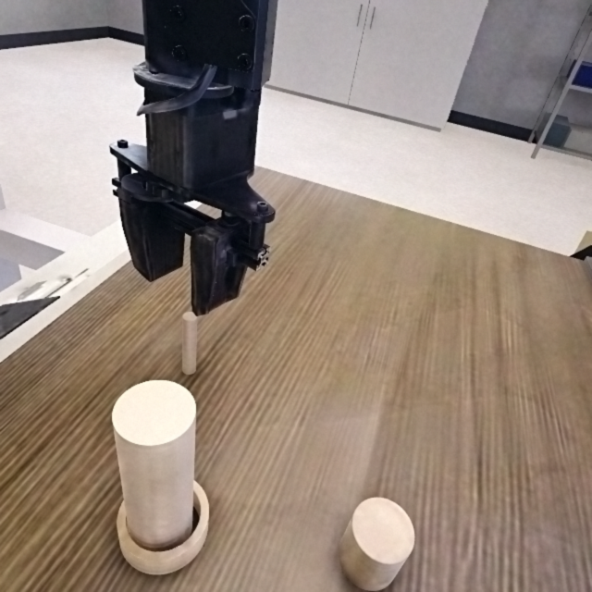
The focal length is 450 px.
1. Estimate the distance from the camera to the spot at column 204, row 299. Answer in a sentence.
The estimated depth of the spot at column 204, row 299 from the camera is 22.0 cm.
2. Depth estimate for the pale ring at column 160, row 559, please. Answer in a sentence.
The estimated depth of the pale ring at column 160, row 559 from the camera is 19.0 cm.
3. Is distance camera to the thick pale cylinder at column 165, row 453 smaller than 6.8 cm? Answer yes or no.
no
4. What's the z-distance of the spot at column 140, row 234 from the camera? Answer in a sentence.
The spot at column 140, row 234 is at a depth of 22.7 cm.
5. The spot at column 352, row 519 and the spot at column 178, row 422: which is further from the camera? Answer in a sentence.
Checking the spot at column 352, row 519 against the spot at column 178, row 422, the farther from the camera turns out to be the spot at column 352, row 519.
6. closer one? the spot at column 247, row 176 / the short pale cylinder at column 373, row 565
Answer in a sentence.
Weighing the spot at column 247, row 176 against the short pale cylinder at column 373, row 565 for camera distance, the nearer is the short pale cylinder at column 373, row 565.
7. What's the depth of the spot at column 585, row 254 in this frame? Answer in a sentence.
From the lens, the spot at column 585, row 254 is about 52.7 cm away.
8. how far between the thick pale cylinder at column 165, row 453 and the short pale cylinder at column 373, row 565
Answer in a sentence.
A string stretched from the thick pale cylinder at column 165, row 453 to the short pale cylinder at column 373, row 565 would measure 10.6 cm.
